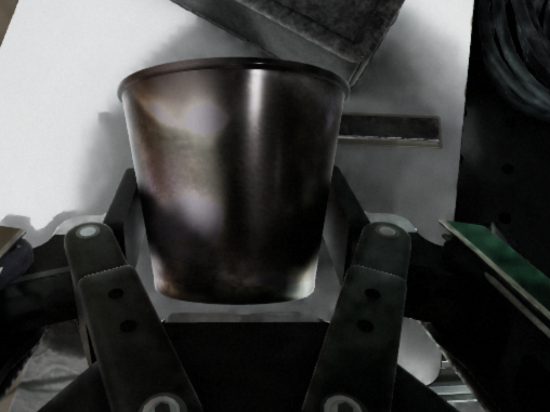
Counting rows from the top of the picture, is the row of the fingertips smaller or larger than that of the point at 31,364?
The row number is smaller for the fingertips.
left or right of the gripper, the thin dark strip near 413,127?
For the thin dark strip near 413,127, it's right.
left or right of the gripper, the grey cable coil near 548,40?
For the grey cable coil near 548,40, it's right.
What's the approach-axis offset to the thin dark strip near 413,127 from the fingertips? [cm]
2.7 cm along the approach axis.
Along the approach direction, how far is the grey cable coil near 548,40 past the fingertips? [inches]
Roughly 3.6 in ahead of the tips.
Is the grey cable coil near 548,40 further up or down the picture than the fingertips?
In the picture, the grey cable coil near 548,40 appears further up.
